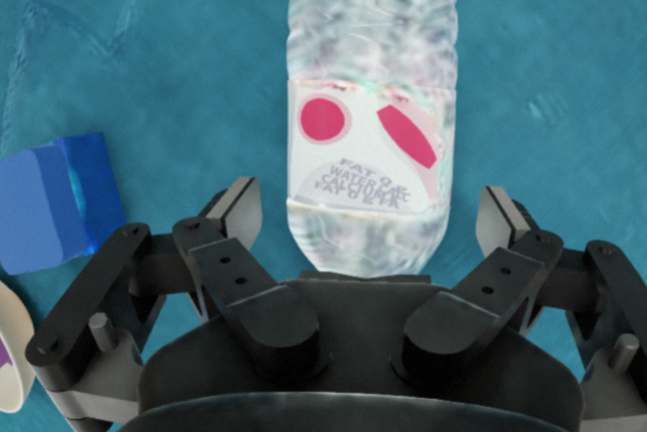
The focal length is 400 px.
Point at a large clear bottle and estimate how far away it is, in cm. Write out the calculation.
Location: (378, 212)
Edges: (286, 58), (457, 60)
Span in the image = √((457 − 286)² + (60 − 58)²) = 171 px
True span ≈ 6.5 cm
Distance = focal length × true span / span in the image = 400 × 6.5 / 171 = 15.2 cm
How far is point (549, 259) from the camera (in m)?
0.097
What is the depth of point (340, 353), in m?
0.068
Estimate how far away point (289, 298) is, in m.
0.069
